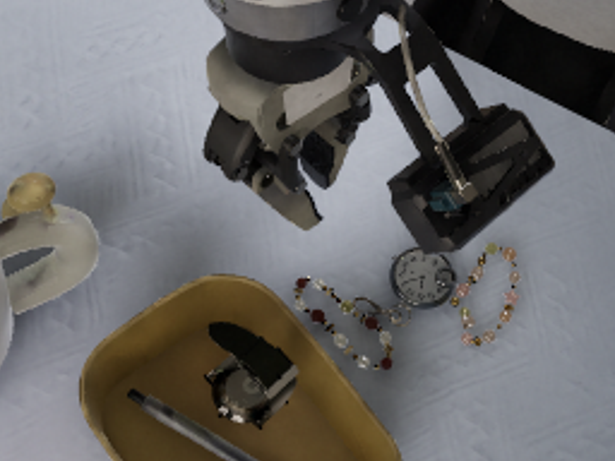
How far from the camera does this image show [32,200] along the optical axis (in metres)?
0.66

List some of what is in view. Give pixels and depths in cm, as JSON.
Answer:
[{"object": "wristwatch", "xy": [251, 385], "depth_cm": 72.0}, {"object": "pen", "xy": [219, 447], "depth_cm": 70.1}, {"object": "silver pocket watch", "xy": [416, 289], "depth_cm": 76.5}, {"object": "mustard-yellow container", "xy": [171, 349], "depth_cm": 73.4}]

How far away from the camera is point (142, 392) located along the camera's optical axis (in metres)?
0.72

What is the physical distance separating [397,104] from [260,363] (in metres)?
0.19

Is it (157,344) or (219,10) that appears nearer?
(219,10)

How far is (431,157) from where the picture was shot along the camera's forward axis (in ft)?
1.73

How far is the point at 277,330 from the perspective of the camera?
0.72 meters

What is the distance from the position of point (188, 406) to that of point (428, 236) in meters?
0.24

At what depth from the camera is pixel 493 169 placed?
1.750 ft

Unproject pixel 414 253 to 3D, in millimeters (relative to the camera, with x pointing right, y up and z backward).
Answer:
(66, -14, -776)

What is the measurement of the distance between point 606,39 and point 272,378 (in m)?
0.37

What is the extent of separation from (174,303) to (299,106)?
0.577ft

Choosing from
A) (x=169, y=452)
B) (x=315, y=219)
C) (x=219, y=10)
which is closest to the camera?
(x=219, y=10)

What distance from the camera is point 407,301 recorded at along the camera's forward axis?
75.9 cm

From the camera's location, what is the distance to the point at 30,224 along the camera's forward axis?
26.33 inches

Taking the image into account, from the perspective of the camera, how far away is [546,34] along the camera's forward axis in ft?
4.28

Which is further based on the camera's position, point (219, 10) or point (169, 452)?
point (169, 452)

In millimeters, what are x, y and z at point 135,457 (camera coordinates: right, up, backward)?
(-94, -124, -705)
